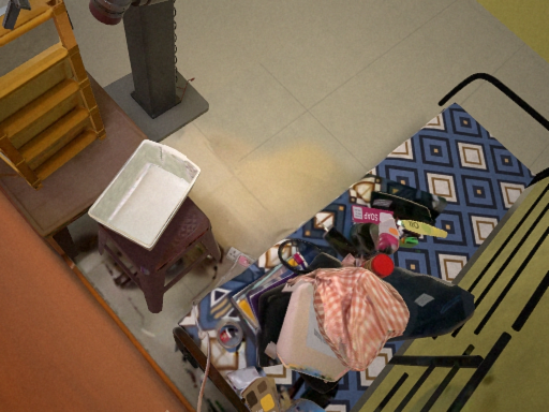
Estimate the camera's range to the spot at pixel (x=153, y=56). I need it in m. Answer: Its depth is about 1.76 meters.
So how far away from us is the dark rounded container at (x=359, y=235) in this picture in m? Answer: Close to 1.69 meters.
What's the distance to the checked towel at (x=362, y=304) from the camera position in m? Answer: Its depth is about 1.28 meters.
